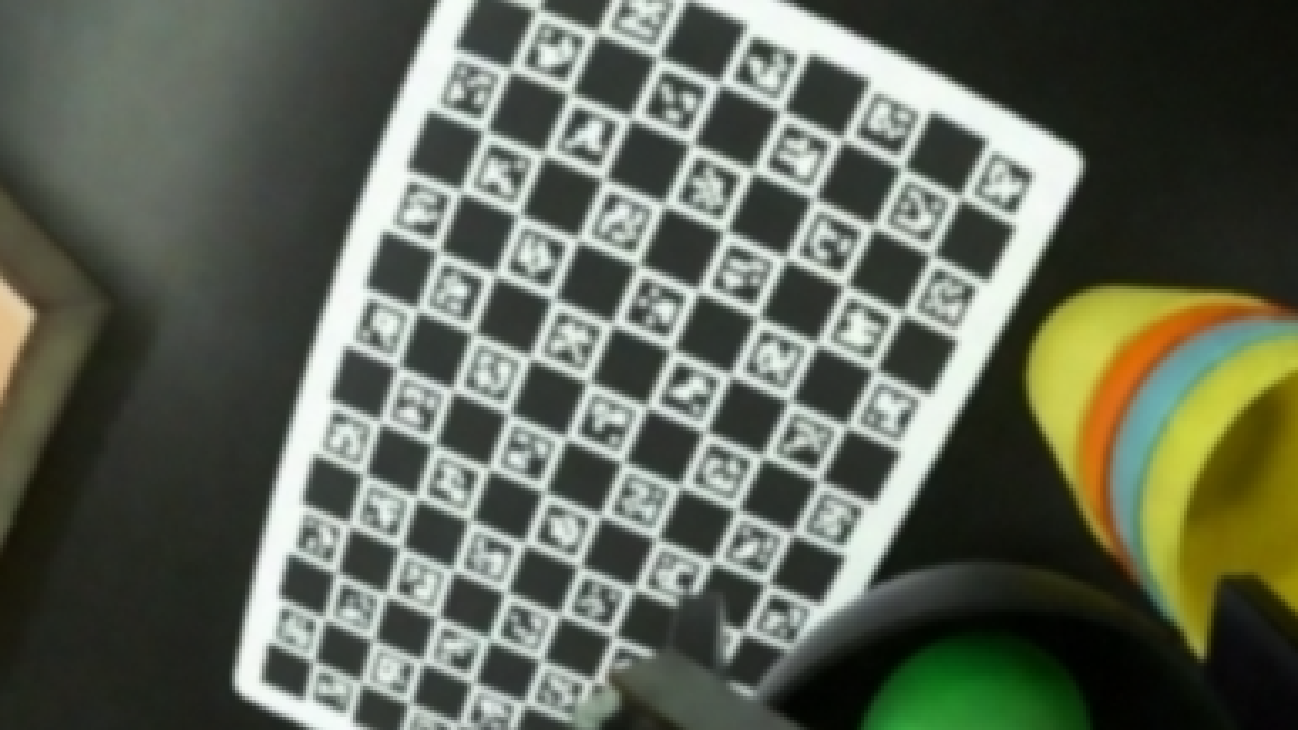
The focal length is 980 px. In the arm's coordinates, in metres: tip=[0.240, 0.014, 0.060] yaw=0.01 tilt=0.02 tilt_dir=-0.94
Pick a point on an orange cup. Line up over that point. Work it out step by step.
Orange cup: at (1121, 371)
Spot straight below the gripper: (870, 401)
Error right in the picture ≈ 0.049 m
Error up in the picture ≈ 0.029 m
Picture right, in the arm's axes = (cos(yaw), sin(yaw)) = (cos(0.01), sin(0.01)) = (1.000, 0.010)
Picture up, in the arm's axes = (-sin(yaw), cos(yaw)) = (-0.010, 1.000)
Move = error right × picture right + error up × picture up = 0.049 × (1.000, 0.010) + 0.029 × (-0.010, 1.000) = (0.049, 0.029) m
Target = tip + move = (0.240, 0.014) + (0.049, 0.029) = (0.289, 0.043) m
Length of the move = √(0.049² + 0.029²) = 0.057 m
Lined up to begin with (within 0.02 m)? 0.057 ≥ 0.02, so no
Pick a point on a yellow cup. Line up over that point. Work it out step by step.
Yellow cup: at (1091, 348)
Spot straight below the gripper: (870, 401)
Error right in the picture ≈ 0.050 m
Error up in the picture ≈ 0.028 m
Picture right, in the arm's axes = (cos(yaw), sin(yaw)) = (cos(0.01), sin(0.01)) = (1.000, 0.010)
Picture up, in the arm's axes = (-sin(yaw), cos(yaw)) = (-0.010, 1.000)
Move = error right × picture right + error up × picture up = 0.050 × (1.000, 0.010) + 0.028 × (-0.010, 1.000) = (0.050, 0.029) m
Target = tip + move = (0.240, 0.014) + (0.050, 0.029) = (0.290, 0.043) m
Length of the move = √(0.050² + 0.029²) = 0.058 m
Lined up to begin with (within 0.02 m)? 0.058 ≥ 0.02, so no
